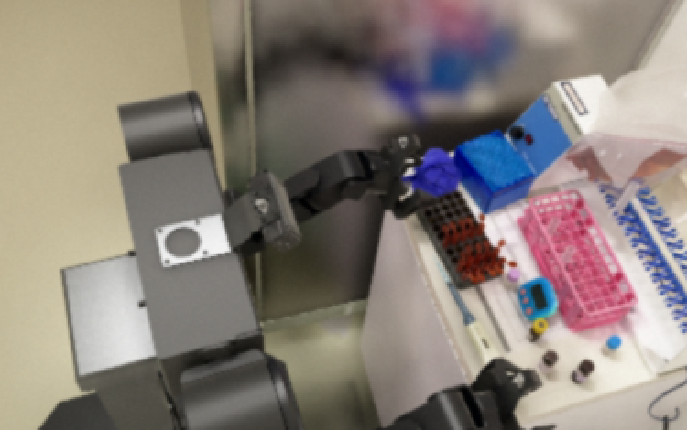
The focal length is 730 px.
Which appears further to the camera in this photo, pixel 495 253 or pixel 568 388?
pixel 495 253

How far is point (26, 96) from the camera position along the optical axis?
8.664ft

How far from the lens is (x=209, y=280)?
81.6 cm

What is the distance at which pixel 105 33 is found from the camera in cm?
284.0

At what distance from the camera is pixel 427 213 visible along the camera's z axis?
4.448ft

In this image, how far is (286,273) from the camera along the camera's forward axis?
5.976 feet

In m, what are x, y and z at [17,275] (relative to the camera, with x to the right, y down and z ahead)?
(-0.981, 0.182, 2.256)

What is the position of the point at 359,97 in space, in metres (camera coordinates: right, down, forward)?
(0.030, -0.216, 1.336)

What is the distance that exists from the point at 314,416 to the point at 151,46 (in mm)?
1568

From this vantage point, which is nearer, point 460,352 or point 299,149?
point 460,352

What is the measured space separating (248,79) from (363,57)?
0.658ft

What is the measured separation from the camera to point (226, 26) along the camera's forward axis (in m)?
1.114

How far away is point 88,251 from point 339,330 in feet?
2.694

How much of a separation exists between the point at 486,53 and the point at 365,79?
9.16 inches

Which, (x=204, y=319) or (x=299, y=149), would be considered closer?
(x=204, y=319)

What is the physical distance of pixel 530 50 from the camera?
1351 mm

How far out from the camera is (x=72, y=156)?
251.2cm
